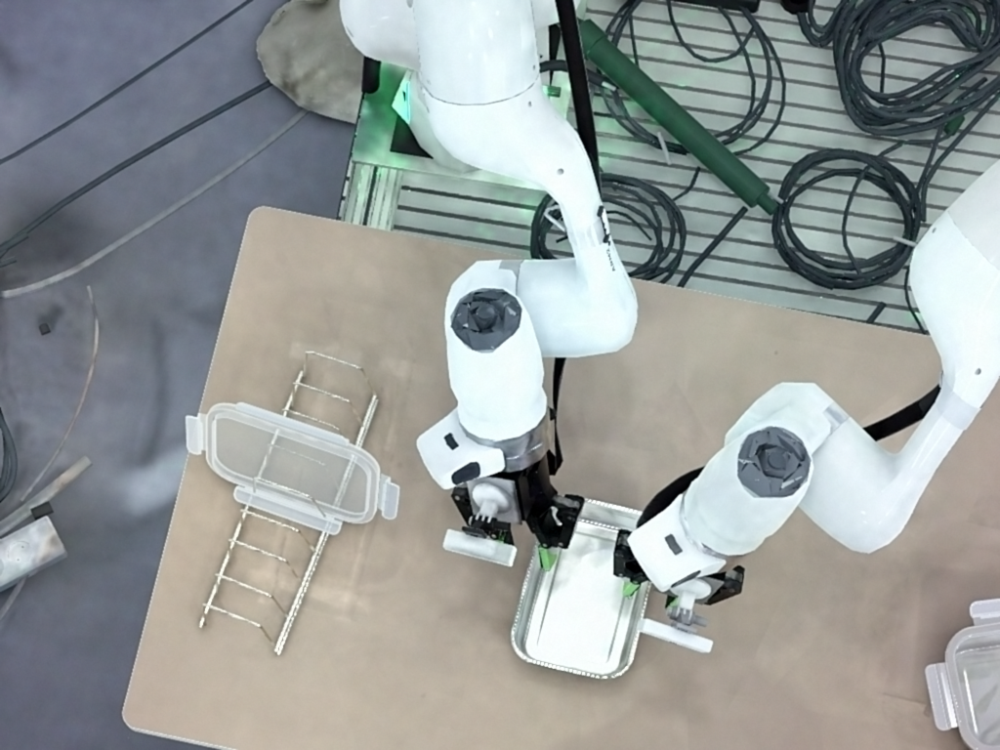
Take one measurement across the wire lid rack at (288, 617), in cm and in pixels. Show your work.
Physical size ≈ 9.2 cm
Opposite edges: (222, 563), (303, 596)
Size in the image = sqrt((303 - 222)^2 + (596 - 563)^2) = 87 px
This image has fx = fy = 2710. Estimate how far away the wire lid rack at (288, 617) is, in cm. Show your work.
Distance = focal length * physical size / size in the image = 2710 * 9.2 / 87 = 286.6 cm
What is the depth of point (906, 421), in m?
2.61
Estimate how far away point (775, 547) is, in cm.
288.1
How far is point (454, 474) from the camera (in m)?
2.64
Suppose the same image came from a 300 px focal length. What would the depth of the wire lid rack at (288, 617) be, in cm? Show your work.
Distance = focal length * physical size / size in the image = 300 * 9.2 / 87 = 31.7 cm
